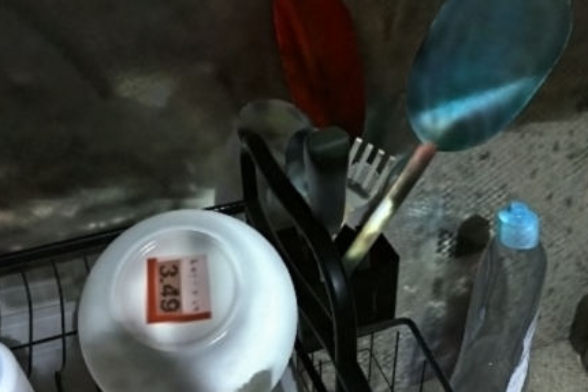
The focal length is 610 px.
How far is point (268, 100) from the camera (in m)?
0.359
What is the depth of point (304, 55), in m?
0.401
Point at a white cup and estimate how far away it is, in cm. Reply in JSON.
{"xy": [177, 283], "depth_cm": 27.1}
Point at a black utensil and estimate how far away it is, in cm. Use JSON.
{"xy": [330, 159], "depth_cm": 22.4}
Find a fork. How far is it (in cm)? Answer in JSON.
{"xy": [356, 196], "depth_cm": 36.1}
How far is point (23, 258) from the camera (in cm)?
39.9
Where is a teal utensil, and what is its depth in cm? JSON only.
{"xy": [454, 94], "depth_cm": 33.2}
